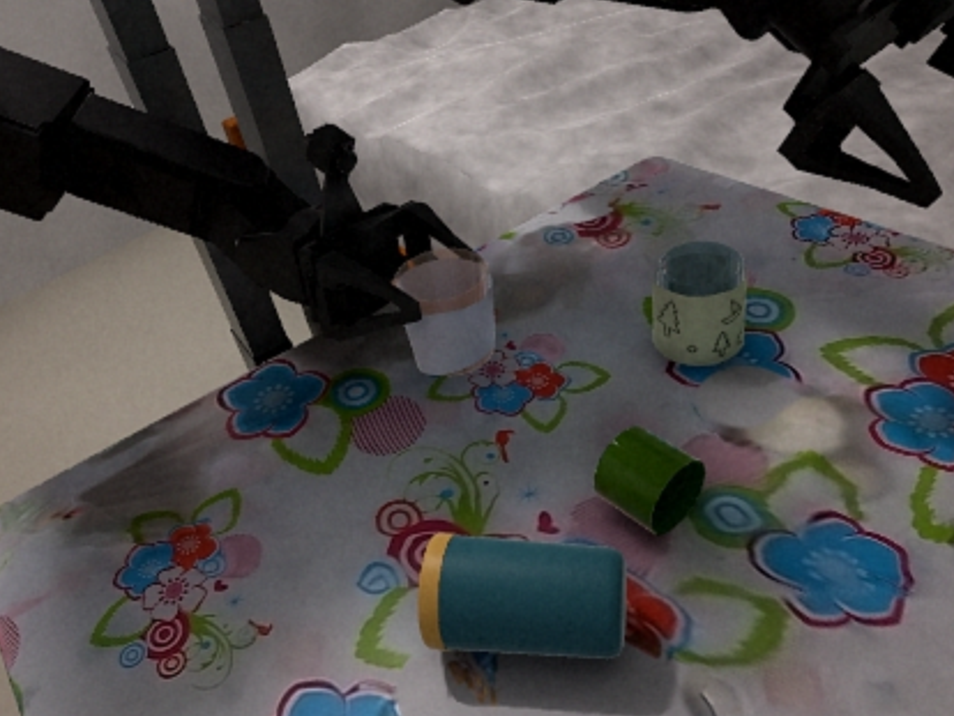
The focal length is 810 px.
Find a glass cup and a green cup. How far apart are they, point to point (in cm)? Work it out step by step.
Glass cup: at (687, 314), depth ≈ 57.7 cm
Green cup: at (660, 503), depth ≈ 51.8 cm
Difference across the image ≈ 13.0 cm
Depth difference = 57.7 − 51.8 = 5.9 cm
Distance = √(difference across the image² + depth difference²) = √(13.0² + 5.9²) = 14.3 cm
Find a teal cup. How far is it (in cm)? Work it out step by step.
Location: (515, 606)
Edge pixels: (419, 591), (626, 601)
Size in the image = √((626 − 419)² + (601 − 591)²) = 207 px
Real size ≈ 10.7 cm
Distance from the camera = focal length × real size / size in the image = 810 × 10.7 / 207 = 41.9 cm
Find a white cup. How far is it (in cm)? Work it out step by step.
Location: (466, 334)
Edge pixels: (435, 250), (466, 372)
Size in the image = √((466 − 435)² + (372 − 250)²) = 126 px
Real size ≈ 9.6 cm
Distance from the camera = focal length × real size / size in the image = 810 × 9.6 / 126 = 61.7 cm
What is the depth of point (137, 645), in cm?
50.2
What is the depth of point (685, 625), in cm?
45.5
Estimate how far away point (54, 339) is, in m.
2.155
